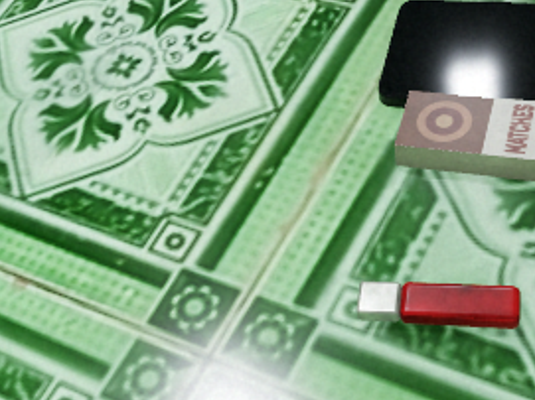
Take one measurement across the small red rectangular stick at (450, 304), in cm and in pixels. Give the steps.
Real span: about 10.2 cm
Endpoints: (357, 299), (520, 308)
Span in the image = sqrt((520 - 357)^2 + (308 - 299)^2) = 163 px
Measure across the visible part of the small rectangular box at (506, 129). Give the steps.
Real span: about 5.7 cm
Endpoints: (501, 177), (510, 98)
Span in the image = sqrt((510 - 501)^2 + (177 - 98)^2) = 80 px
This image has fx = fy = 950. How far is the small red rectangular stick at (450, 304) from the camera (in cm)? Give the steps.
Distance from the camera = focal length * real span / span in the image = 950 * 10.2 / 163 = 59.4 cm
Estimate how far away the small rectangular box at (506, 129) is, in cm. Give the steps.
Distance from the camera = focal length * real span / span in the image = 950 * 5.7 / 80 = 67.7 cm
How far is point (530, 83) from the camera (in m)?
0.690
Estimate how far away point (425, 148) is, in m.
0.667
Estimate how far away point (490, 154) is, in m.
0.650
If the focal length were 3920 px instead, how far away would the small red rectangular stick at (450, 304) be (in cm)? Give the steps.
Distance from the camera = focal length * real span / span in the image = 3920 * 10.2 / 163 = 245.3 cm
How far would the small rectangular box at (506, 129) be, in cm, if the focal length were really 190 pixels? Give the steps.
Distance from the camera = focal length * real span / span in the image = 190 * 5.7 / 80 = 13.5 cm
